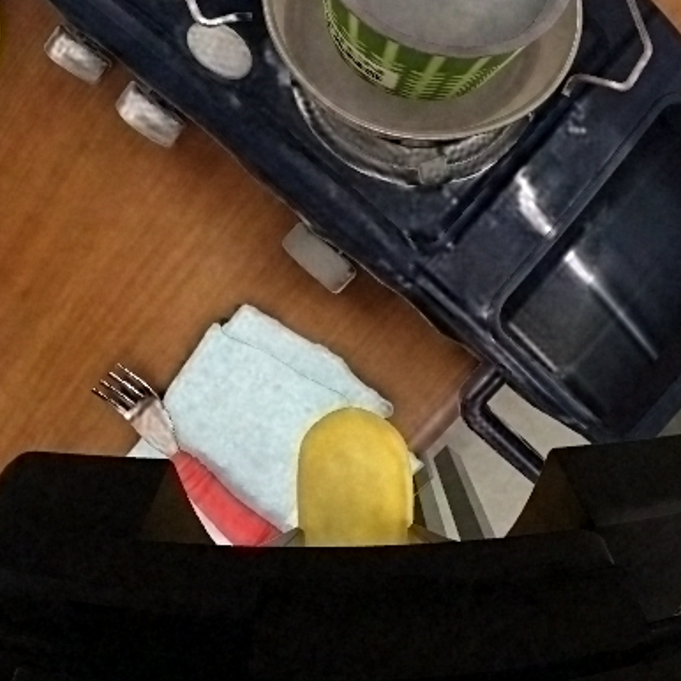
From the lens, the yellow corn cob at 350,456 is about 13cm away.
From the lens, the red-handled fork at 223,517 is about 23cm away.
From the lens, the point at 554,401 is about 19cm away.
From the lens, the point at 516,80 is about 15cm away.
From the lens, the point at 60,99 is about 20cm away.
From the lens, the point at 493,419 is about 19cm away.
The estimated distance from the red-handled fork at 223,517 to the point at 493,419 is 13cm.
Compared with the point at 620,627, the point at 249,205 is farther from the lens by 19cm.
